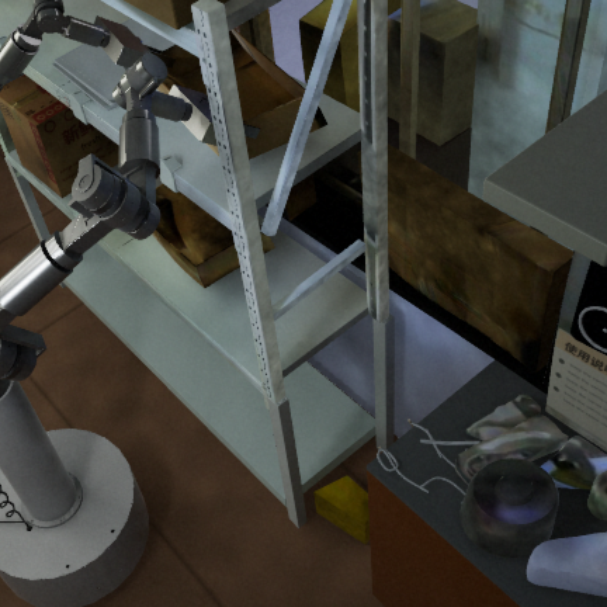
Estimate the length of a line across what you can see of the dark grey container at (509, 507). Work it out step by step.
True size ≈ 20.7 cm
Opposite edges: (497, 556), (521, 459)
Size in pixels = √((521 − 497)² + (556 − 459)²) = 100 px
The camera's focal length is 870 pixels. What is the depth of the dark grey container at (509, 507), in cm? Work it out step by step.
Depth = focal length × true size / size in pixels = 870 × 20.7 / 100 = 180.1 cm
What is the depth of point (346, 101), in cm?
233.6
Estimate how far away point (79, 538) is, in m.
2.53
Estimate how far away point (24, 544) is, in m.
2.55
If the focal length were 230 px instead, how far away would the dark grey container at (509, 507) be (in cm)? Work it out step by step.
Depth = focal length × true size / size in pixels = 230 × 20.7 / 100 = 47.6 cm
